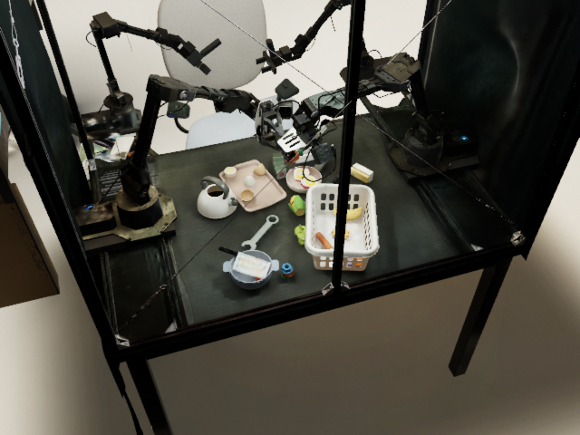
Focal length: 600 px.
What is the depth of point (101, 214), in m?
1.745
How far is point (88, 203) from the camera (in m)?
2.075
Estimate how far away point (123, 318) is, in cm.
160.4
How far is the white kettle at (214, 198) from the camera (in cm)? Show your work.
Real span ≈ 13.1 cm
Opposite edges: (198, 196), (238, 202)
Span in pixels = √((238 − 198)² + (202 − 196)²) = 40 px
Distance from the camera = focal length × real span ÷ span in pixels = 600 × 13.1 ÷ 40 = 196.5 cm
